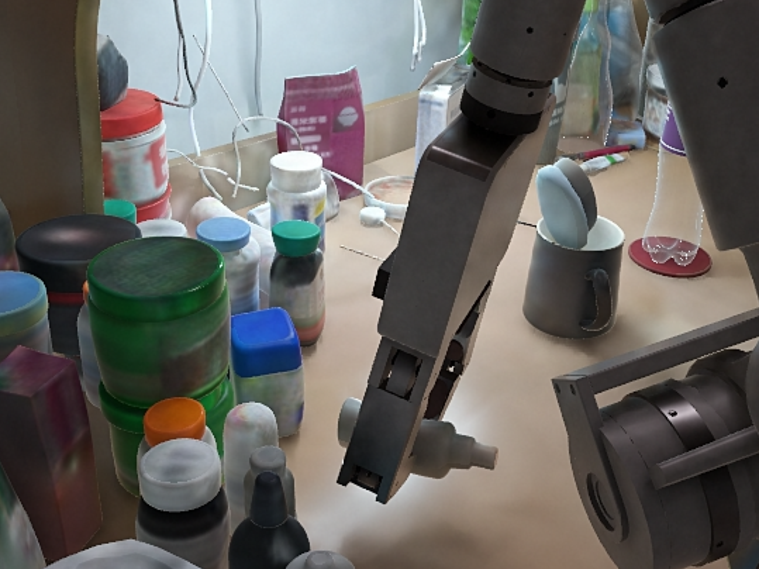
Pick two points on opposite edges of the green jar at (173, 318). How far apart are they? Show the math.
Physical size ~ 9.4 cm
Edge pixels: (91, 330), (230, 310)
Apparent size = sqrt((230 - 91)**2 + (330 - 310)**2) = 140 px
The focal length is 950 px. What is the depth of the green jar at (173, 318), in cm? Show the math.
Distance = focal length * physical size / apparent size = 950 * 9.4 / 140 = 63.8 cm
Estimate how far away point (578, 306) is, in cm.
92.1
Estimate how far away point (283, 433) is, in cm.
78.1
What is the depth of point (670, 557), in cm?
42.7
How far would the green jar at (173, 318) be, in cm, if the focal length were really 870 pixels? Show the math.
Distance = focal length * physical size / apparent size = 870 * 9.4 / 140 = 58.4 cm
